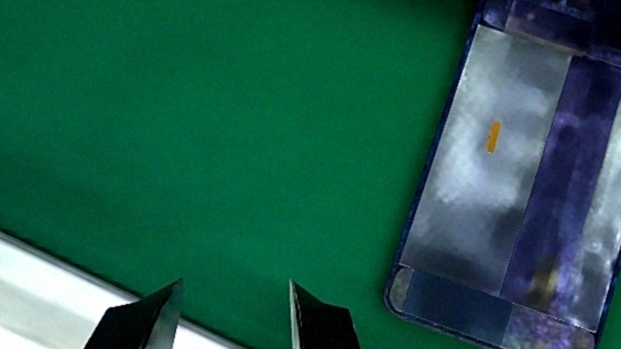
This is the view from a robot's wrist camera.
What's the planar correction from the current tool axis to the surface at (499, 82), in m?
0.094 m right, 0.050 m up
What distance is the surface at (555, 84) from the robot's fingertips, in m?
0.144 m
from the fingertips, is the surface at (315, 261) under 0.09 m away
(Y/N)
Y
